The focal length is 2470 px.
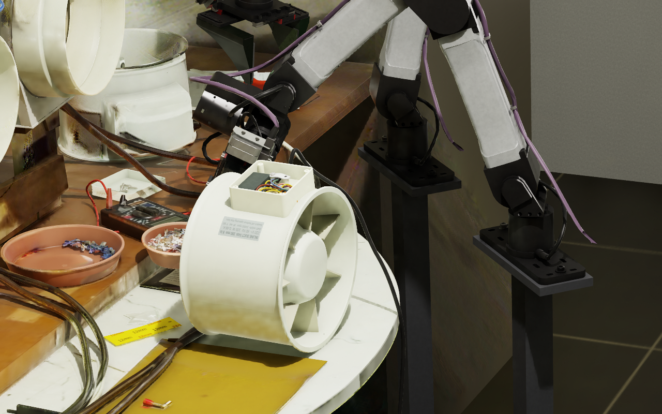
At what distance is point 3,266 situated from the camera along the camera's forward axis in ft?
10.973

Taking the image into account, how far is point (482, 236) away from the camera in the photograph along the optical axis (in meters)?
3.444

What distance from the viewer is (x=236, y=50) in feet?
11.805

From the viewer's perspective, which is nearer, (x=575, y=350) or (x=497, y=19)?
(x=497, y=19)

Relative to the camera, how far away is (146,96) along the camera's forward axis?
3.669 meters

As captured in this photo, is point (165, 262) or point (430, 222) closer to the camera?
point (165, 262)

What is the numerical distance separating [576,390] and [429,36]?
84.8 cm

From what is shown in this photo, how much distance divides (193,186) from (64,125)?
26.4 centimetres

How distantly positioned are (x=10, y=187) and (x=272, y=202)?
0.515m

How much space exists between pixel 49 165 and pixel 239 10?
0.373m

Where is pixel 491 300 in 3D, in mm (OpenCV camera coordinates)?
(311, 181, 4795)

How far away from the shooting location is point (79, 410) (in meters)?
2.964

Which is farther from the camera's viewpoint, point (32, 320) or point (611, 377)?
point (611, 377)

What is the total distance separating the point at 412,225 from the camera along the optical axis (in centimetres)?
376.0

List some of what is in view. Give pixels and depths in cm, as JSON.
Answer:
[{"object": "black cable", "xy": [399, 408], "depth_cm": 326.3}, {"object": "small clear plastic bag", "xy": [150, 314], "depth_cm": 324.6}, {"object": "white cylindrical housing", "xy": [291, 263], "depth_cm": 306.5}, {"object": "thick black cables", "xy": [109, 394], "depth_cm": 299.8}]

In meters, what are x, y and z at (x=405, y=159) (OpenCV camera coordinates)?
(0.112, -0.071, 3.711)

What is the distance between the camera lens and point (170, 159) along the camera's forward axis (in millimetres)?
3719

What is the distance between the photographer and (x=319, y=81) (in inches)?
130.14
